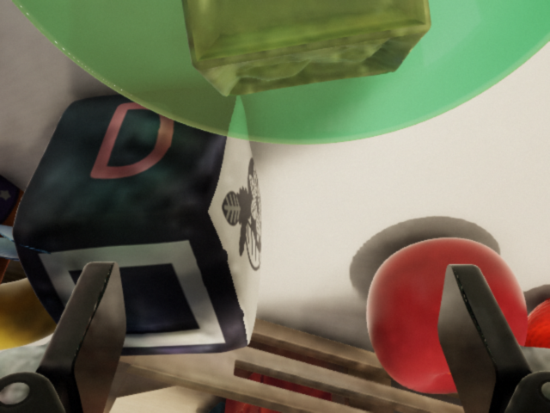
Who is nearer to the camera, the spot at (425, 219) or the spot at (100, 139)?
The spot at (100, 139).
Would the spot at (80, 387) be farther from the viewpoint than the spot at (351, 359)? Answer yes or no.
No.
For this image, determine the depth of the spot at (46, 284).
23.3 cm.
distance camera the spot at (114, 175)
22.9 cm.
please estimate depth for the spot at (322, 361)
40.1 cm.
